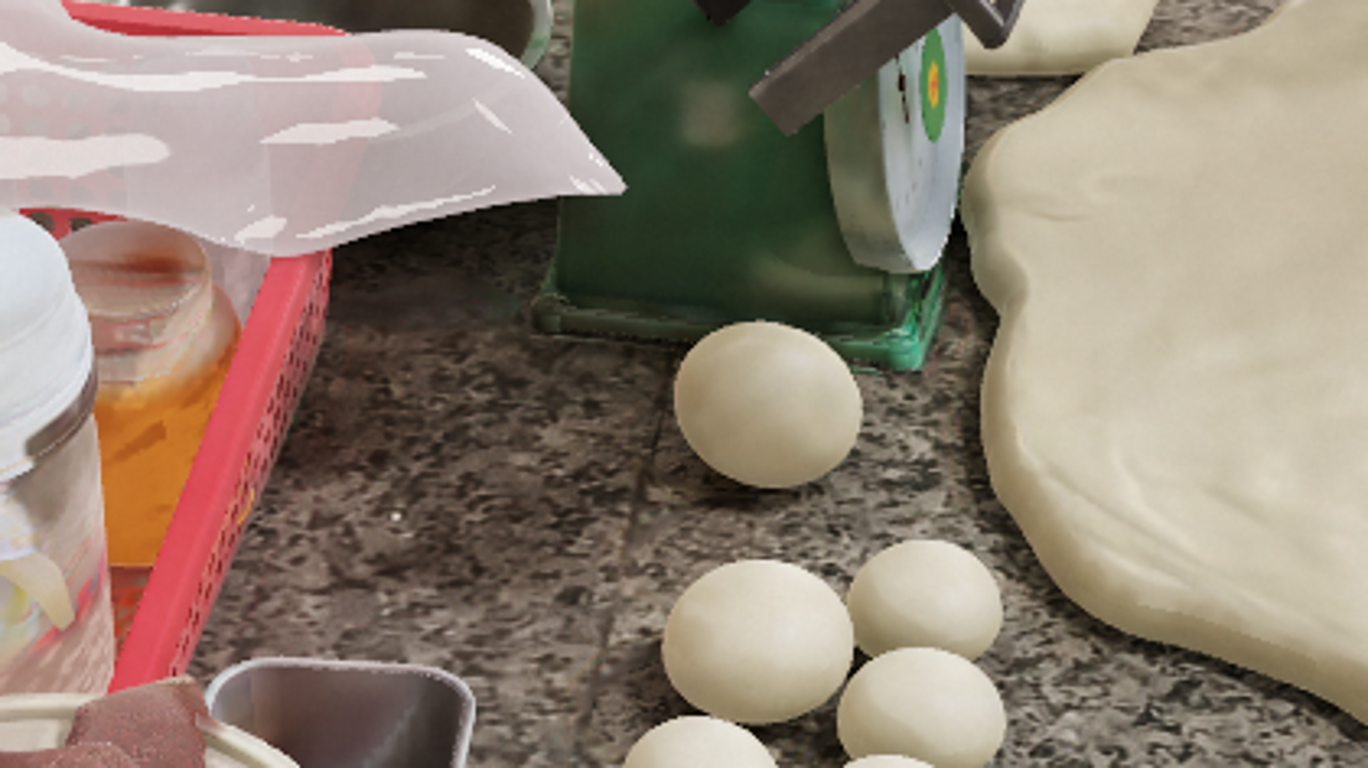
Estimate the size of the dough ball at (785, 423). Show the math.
Actual size ≈ 6.3 cm
Edges: (703, 341), (830, 468)
Apparent size = √((830 − 703)² + (468 − 341)²) = 180 px
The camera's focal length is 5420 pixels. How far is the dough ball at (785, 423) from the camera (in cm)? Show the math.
Depth = focal length × actual size / apparent size = 5420 × 6.3 / 180 = 189.7 cm
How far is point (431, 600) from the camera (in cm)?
187.1
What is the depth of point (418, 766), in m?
1.753
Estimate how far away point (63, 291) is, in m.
1.717
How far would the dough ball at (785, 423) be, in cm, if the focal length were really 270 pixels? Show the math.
Depth = focal length × actual size / apparent size = 270 × 6.3 / 180 = 9.4 cm
